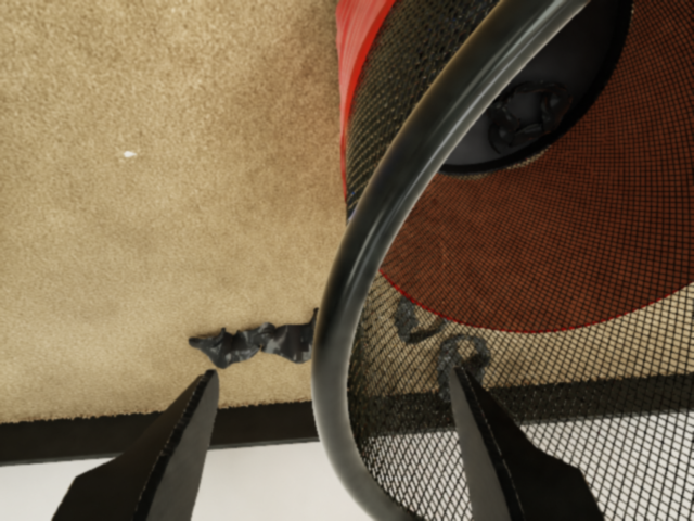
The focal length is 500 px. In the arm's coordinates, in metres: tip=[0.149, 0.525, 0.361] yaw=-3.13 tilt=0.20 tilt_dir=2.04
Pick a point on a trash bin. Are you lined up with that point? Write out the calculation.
Trash bin: at (557, 265)
Going straight down, the gripper lands at: (306, 47)
Offset right in the image ≈ 0.140 m
Offset up in the image ≈ -0.094 m
Image right, in the arm's axes = (cos(yaw), sin(yaw)) = (cos(-3.13), sin(-3.13)) = (-1.000, -0.012)
Image up, in the arm's axes = (-sin(yaw), cos(yaw)) = (0.012, -1.000)
Move = offset right × image right + offset up × image up = 0.140 × (-1.000, -0.012) + (-0.094) × (0.012, -1.000) = (-0.141, 0.092) m
New position = tip + move = (0.149, 0.525) + (-0.141, 0.092) = (0.008, 0.617) m
Length of the move = √((-0.141)² + 0.092²) = 0.168 m
Lined up (within 0.02 m)? 0.168 ≥ 0.02, so no
